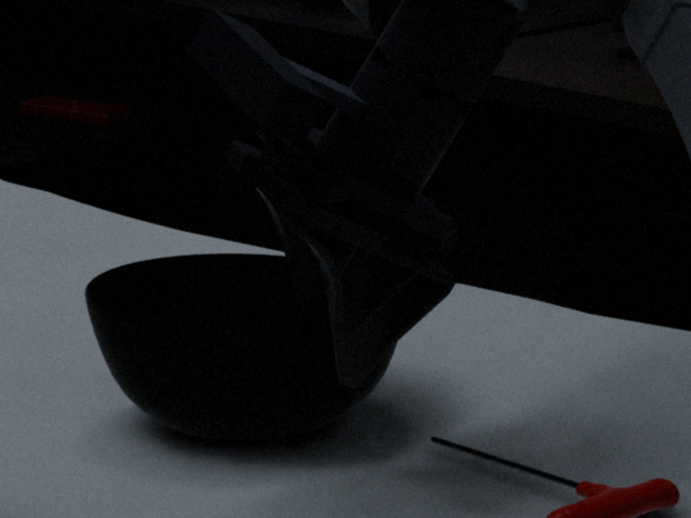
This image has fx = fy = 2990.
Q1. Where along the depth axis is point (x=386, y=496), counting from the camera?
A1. around 4.9 feet

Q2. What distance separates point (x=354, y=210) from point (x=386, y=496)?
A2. around 0.5 feet

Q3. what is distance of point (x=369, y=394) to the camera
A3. around 5.4 feet

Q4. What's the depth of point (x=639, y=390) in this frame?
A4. around 5.2 feet

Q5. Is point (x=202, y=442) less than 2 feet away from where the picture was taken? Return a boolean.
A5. false

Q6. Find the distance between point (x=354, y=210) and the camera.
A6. around 4.8 feet

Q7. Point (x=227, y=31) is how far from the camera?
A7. around 4.7 feet

